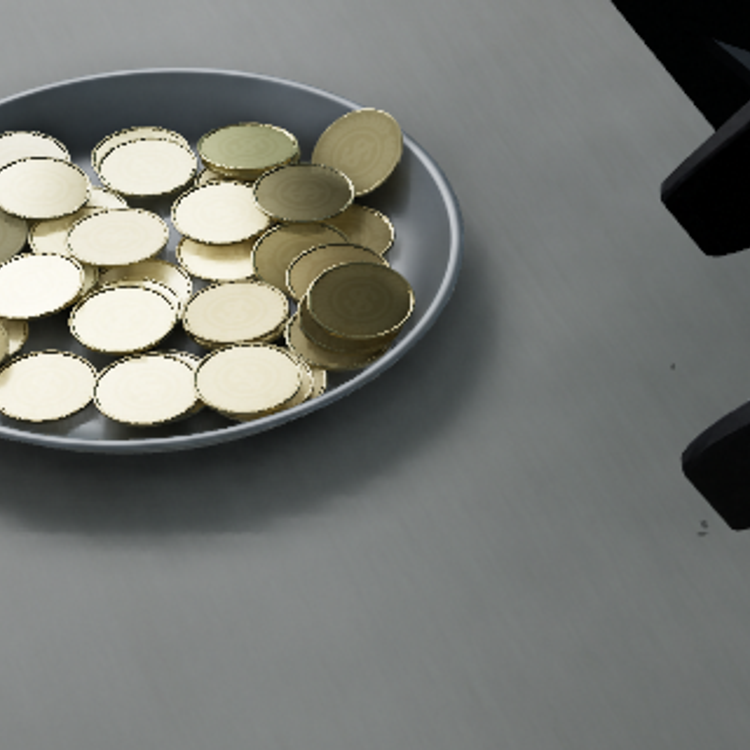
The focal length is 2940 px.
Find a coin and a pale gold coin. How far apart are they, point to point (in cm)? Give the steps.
Coin: pixel (369, 294), depth ≈ 92.4 cm
Pale gold coin: pixel (43, 235), depth ≈ 96.0 cm
Offset in the image plane ≈ 10.9 cm
Depth offset = 96.0 - 92.4 = 3.6 cm
Distance = √(offset in the image plane² + depth offset²) = √(10.9² + 3.6²) = 11.5 cm
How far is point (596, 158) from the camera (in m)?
1.00
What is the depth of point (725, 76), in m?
1.23
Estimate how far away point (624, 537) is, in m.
0.86
